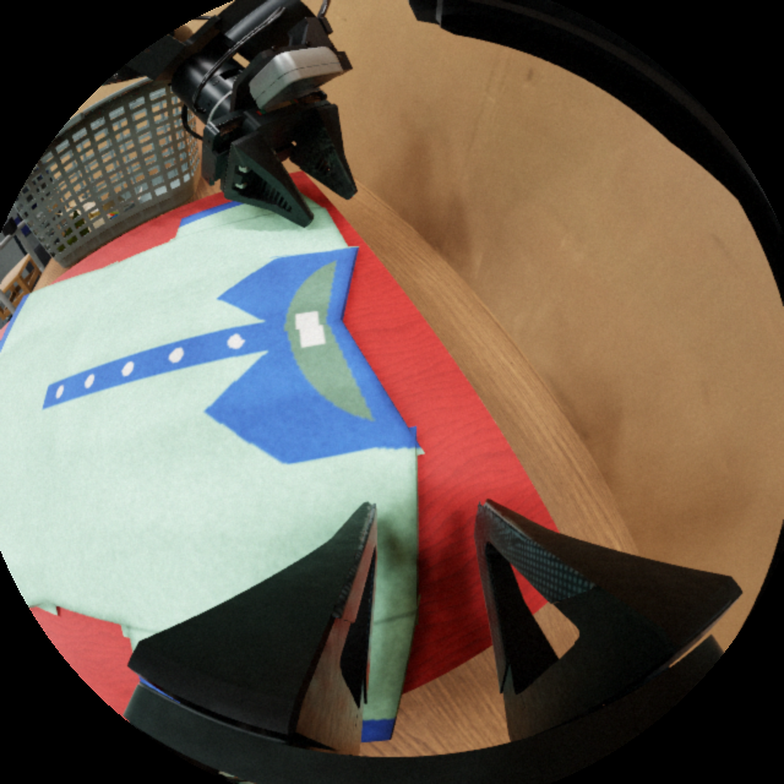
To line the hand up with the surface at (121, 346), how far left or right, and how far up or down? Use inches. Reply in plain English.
Move 6.9 in left and 2.3 in up to align with the surface at (121, 346).

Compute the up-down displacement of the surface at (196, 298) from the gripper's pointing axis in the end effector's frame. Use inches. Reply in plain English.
You need 3.1 in up.

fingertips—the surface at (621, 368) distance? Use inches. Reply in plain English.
Close to 7.4 in.

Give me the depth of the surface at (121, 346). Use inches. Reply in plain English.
Around 4.7 in.

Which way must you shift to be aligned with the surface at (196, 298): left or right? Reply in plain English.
Looks like left.

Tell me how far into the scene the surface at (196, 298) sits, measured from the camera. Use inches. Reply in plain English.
Its depth is about 5.6 in.

